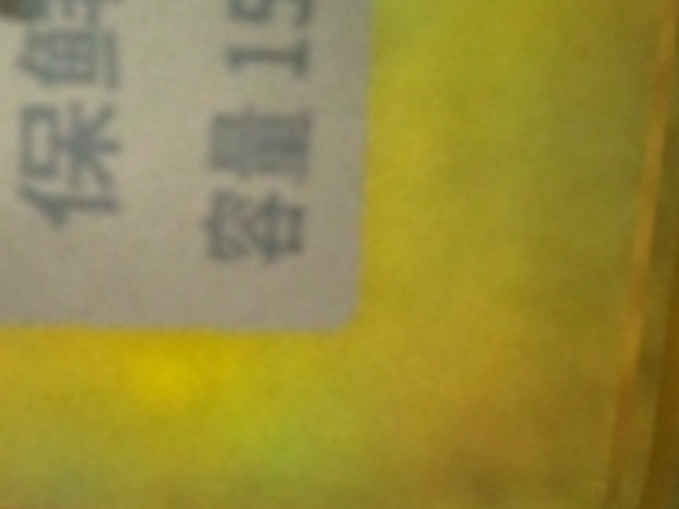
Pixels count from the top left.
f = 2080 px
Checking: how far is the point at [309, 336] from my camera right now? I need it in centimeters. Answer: 12.7 cm
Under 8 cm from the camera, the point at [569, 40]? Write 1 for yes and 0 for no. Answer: 0
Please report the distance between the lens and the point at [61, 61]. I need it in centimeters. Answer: 11.9 cm
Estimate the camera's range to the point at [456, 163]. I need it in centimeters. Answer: 12.4 cm
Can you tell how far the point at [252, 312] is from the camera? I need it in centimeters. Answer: 12.6 cm
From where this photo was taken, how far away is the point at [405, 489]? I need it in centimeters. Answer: 13.1 cm
